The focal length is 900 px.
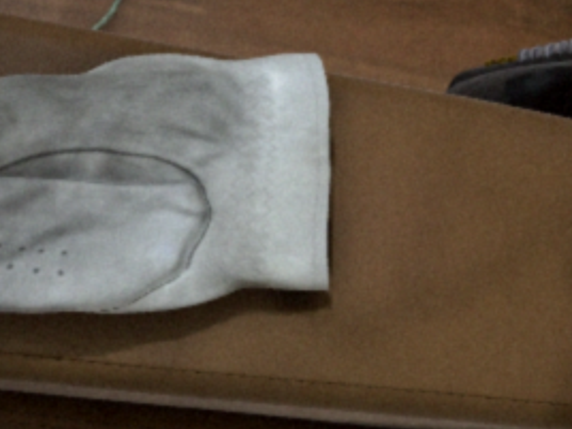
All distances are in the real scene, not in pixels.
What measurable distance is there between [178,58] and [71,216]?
2.31 inches

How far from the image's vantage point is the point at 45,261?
23.0 cm

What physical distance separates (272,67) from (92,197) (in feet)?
0.213

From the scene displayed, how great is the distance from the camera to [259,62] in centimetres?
26.3

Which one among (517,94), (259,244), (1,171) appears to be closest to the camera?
(1,171)

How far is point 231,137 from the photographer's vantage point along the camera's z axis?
0.832ft

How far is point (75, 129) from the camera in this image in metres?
0.231

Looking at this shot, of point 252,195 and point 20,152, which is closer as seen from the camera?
point 20,152

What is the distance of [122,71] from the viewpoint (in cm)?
24.9

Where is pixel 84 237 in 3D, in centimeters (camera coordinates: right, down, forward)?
(-5.1, 0.6, 23.5)

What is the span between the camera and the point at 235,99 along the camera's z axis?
0.254 metres

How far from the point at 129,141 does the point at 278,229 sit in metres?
0.046

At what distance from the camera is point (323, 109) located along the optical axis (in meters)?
0.259

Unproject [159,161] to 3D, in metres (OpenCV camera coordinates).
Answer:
(-0.033, -0.014, 0.243)

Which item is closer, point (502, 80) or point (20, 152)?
point (20, 152)

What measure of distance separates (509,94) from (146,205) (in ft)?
1.587

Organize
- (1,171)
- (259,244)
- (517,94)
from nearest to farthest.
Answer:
1. (1,171)
2. (259,244)
3. (517,94)

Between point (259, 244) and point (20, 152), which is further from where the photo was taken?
point (259, 244)

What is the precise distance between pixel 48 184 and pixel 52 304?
0.029 m

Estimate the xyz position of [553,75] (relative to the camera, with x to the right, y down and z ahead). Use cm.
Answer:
(19.0, -9.9, 62.6)

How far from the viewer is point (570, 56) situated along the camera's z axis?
74.3 centimetres

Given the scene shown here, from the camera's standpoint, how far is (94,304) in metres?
0.233

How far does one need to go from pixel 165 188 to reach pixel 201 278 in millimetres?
26
